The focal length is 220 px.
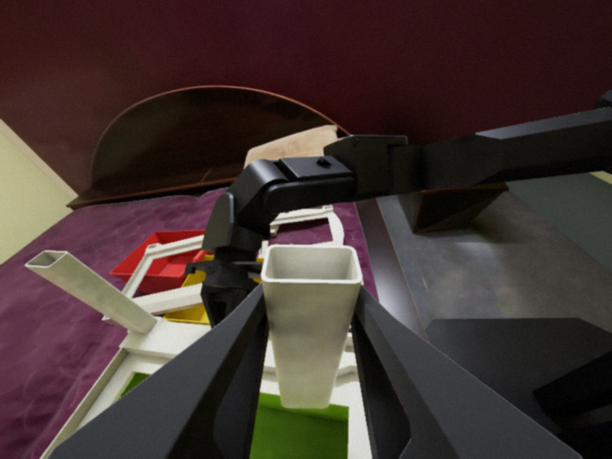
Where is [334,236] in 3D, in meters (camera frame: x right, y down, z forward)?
(0.117, 0.028, 0.910)

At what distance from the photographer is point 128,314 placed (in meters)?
0.276

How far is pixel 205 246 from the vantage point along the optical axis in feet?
0.939

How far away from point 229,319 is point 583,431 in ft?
3.078

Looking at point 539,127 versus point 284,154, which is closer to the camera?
point 539,127

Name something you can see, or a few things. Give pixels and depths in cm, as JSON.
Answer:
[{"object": "white plastic leg", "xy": [293, 289], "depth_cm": 8.2}]

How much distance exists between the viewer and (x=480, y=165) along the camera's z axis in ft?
1.171

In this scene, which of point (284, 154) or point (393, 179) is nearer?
point (393, 179)

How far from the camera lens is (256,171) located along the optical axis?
0.968 ft

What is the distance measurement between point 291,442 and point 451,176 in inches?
20.08

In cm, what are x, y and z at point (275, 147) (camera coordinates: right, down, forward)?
(-17.9, -47.6, 127.9)

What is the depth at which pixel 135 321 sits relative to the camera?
0.285m

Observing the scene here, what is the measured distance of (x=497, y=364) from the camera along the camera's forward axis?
0.731 metres

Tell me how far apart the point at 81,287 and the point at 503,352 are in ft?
3.647

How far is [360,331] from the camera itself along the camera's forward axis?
0.302ft

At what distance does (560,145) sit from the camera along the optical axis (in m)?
0.306

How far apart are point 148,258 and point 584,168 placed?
108.3 cm
